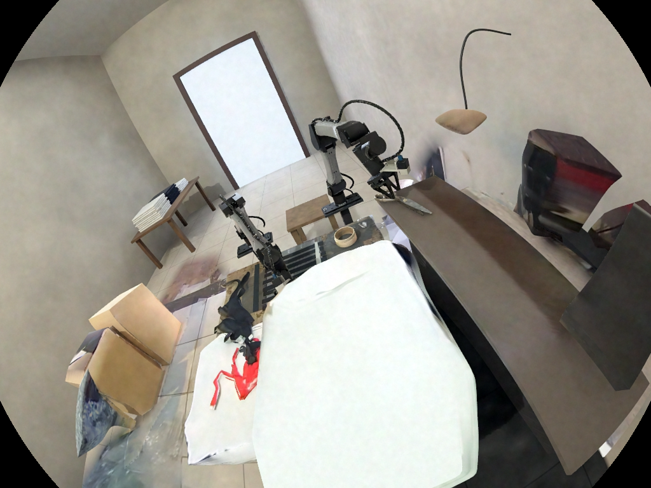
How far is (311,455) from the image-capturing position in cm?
33.4

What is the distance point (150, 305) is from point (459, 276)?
1.789m

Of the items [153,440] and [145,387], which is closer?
[153,440]

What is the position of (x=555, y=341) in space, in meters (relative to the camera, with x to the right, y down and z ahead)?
(0.426, 0.180, 0.294)

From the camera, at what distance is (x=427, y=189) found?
2.694 feet

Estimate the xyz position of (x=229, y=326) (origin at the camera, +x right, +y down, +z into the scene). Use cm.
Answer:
(-36.6, 31.5, 86.9)

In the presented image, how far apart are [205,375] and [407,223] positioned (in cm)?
80.3

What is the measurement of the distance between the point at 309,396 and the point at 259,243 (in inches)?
23.14

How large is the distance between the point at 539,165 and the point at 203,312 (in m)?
2.064

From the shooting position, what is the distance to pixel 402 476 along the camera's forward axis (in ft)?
0.821

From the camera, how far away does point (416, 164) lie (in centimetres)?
193.2

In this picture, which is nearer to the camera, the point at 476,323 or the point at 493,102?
the point at 476,323

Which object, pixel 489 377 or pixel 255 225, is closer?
pixel 489 377

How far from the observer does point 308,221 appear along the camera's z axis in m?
1.546

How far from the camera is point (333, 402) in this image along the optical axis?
41.6 centimetres

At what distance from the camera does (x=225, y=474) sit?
69.1 centimetres

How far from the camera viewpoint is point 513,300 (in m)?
0.402
